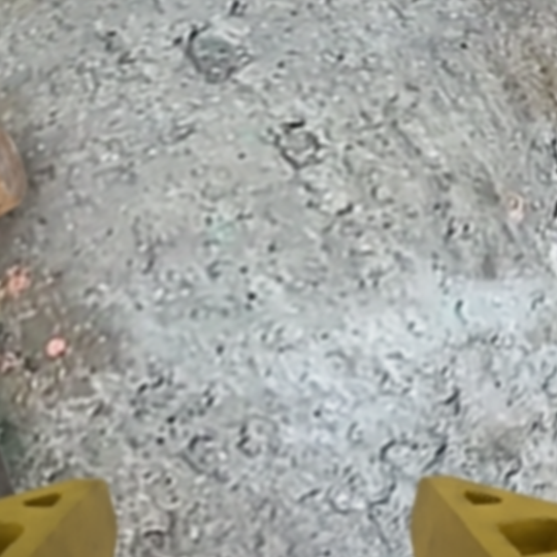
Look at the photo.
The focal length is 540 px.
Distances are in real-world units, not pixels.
The distance of the spot at (10,160) from the spot at (78,484) is about 15.9 cm.
The offset in depth of the spot at (78,484) relative to the spot at (41,554) is 2.2 cm.
The camera is separated from the spot at (457,495) by 7.5 cm.
From the camera's viewpoint, the closer of the spot at (10,160) and the spot at (65,511) is the spot at (65,511).
The distance separating the spot at (65,511) and the spot at (41,554) is roughly 1.1 cm.
